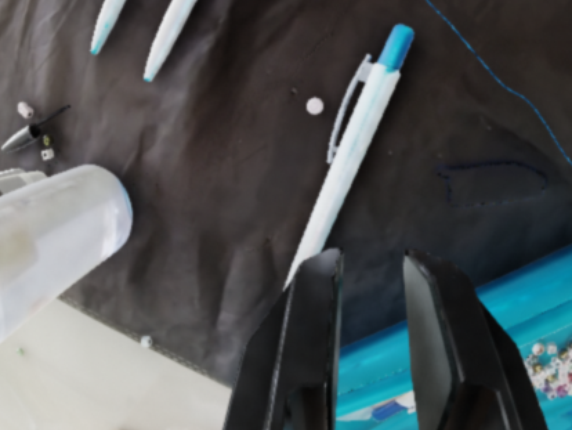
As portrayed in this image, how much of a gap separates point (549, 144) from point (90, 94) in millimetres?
220

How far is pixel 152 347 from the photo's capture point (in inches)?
8.86

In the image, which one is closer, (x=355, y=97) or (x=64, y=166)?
(x=355, y=97)

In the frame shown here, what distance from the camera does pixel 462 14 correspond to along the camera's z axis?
0.144 meters

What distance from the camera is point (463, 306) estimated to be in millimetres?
63

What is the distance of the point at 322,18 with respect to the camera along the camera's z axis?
6.18 inches

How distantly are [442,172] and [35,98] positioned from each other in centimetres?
21.6

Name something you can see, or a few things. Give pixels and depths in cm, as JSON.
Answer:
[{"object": "white pen", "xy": [358, 127], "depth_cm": 15.6}, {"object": "tall white bottle", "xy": [11, 237], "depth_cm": 12.2}]

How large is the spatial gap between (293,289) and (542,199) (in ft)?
0.475

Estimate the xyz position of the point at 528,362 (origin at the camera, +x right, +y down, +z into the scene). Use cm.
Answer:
(12.3, 7.5, 17.3)

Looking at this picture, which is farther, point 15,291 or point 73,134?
point 73,134

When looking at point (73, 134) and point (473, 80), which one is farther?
point (73, 134)

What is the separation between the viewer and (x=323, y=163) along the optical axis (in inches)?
6.91

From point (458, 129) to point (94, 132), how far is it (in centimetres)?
17.5

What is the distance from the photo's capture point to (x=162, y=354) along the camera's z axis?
0.226 meters

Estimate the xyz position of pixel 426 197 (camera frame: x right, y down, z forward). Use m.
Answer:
(0.061, -0.008, 0.170)

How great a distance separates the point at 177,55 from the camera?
0.571ft

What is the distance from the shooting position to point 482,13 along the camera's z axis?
14.2cm
